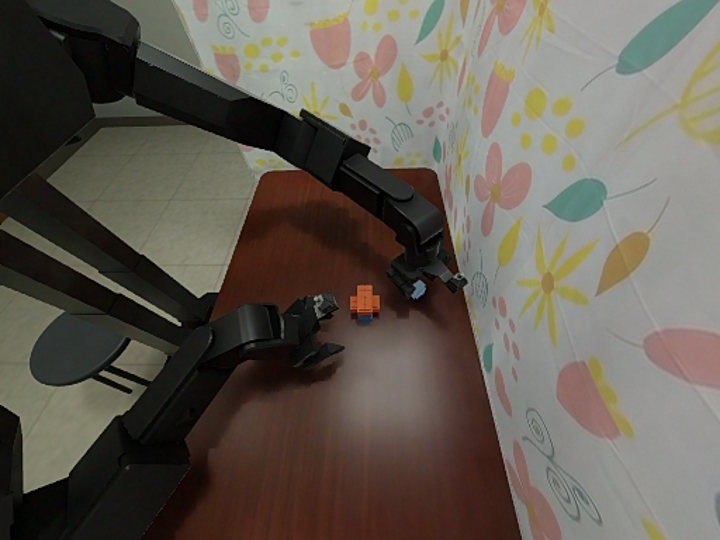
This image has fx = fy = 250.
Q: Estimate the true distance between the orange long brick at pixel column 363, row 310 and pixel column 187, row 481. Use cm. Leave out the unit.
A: 41.8
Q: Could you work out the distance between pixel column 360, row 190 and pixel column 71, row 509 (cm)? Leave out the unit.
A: 56.1
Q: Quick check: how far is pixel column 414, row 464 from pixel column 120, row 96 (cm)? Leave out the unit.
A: 76.8
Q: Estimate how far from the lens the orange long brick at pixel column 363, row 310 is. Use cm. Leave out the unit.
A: 52.1
